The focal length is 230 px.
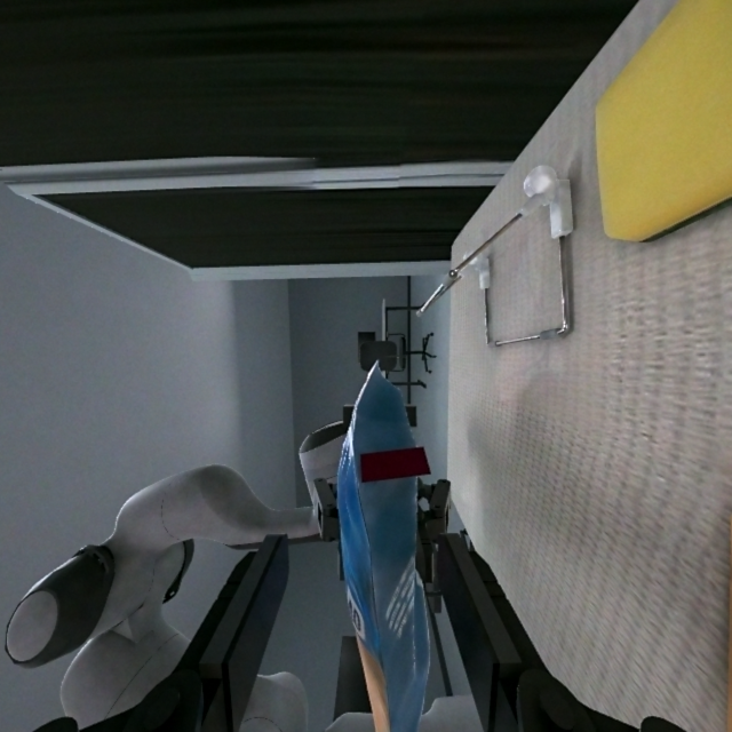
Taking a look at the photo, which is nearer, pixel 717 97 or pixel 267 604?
pixel 267 604

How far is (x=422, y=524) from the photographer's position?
161mm

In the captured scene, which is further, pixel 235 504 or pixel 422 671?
pixel 235 504

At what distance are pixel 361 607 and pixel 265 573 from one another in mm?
36

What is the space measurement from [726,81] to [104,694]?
2.487 feet

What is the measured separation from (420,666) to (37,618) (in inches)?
19.63

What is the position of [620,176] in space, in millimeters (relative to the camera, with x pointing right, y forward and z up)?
(150, 135, 112)

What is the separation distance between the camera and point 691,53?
10.4cm

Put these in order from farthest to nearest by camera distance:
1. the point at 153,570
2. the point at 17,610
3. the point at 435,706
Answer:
1. the point at 153,570
2. the point at 435,706
3. the point at 17,610

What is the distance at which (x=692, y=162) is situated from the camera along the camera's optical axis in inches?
4.16

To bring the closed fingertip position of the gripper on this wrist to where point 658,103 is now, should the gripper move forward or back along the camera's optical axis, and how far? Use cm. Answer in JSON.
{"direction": "forward", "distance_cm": 2.9}

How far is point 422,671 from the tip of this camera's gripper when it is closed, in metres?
0.060

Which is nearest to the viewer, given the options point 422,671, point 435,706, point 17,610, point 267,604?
point 267,604

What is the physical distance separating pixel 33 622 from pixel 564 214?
2.401ft

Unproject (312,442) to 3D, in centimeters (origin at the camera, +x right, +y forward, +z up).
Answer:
(-8.5, 36.7, -12.2)

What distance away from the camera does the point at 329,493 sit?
0.645 ft

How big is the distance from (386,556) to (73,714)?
1.912 ft

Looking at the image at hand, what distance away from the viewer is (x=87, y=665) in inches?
12.36

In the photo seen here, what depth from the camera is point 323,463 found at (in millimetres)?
352

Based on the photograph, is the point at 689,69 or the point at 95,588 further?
the point at 95,588

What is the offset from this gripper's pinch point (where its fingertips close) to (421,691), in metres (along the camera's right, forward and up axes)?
(0.024, 0.008, -0.062)

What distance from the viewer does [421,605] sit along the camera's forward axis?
114 mm

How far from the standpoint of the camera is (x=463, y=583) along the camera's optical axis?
0.222ft

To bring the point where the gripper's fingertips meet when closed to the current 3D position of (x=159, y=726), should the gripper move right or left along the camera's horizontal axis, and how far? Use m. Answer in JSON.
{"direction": "left", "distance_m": 0.036}

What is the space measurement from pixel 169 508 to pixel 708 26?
633 millimetres

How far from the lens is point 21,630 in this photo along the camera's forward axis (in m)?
0.275

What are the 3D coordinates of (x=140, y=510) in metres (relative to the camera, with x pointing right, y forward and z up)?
(-0.355, 0.359, -0.228)
